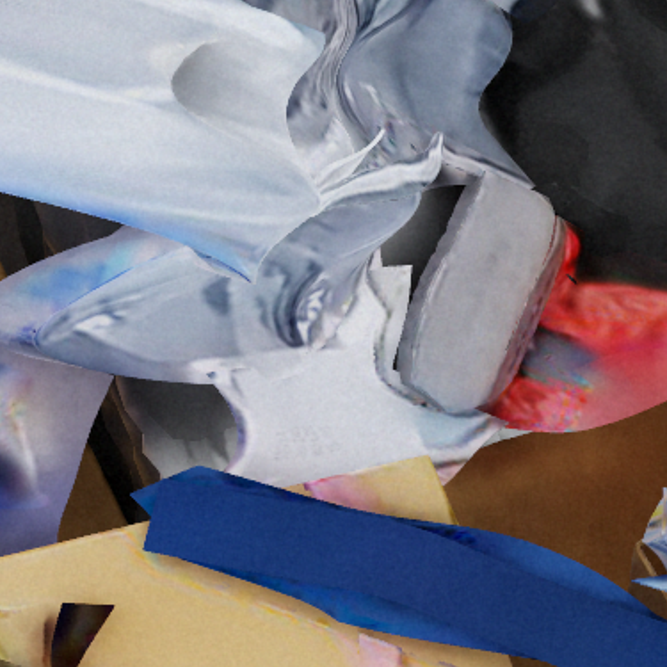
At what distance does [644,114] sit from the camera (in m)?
2.577

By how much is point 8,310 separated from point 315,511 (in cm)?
23.5

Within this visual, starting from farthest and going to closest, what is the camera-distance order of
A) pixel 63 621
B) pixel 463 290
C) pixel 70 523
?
1. pixel 70 523
2. pixel 463 290
3. pixel 63 621

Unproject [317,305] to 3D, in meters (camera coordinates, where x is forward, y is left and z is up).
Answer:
(2.518, 0.009, 0.017)

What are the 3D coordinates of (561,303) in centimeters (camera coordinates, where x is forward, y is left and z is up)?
(255.7, -13.6, 1.8)

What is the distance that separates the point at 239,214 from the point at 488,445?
1.139 feet

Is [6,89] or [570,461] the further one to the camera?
[570,461]

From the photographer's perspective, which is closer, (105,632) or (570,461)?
(105,632)

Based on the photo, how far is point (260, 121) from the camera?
2.360 meters

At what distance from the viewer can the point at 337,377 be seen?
2.501 meters

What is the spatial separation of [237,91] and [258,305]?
0.166 m

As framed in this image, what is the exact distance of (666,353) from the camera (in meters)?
2.523

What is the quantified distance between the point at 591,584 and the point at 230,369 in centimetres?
25.6

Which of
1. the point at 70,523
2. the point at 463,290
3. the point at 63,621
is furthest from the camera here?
the point at 70,523

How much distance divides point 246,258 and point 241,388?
0.550ft

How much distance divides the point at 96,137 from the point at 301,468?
24.4 cm

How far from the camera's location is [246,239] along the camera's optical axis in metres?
2.319

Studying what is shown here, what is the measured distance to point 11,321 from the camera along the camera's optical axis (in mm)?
2491

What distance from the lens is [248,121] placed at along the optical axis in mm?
2359

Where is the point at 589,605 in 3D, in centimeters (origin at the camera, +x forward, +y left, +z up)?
(237.2, -14.2, -15.1)

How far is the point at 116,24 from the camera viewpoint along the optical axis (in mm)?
2352

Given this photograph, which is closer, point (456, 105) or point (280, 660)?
point (280, 660)

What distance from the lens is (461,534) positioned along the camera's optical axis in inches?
94.27
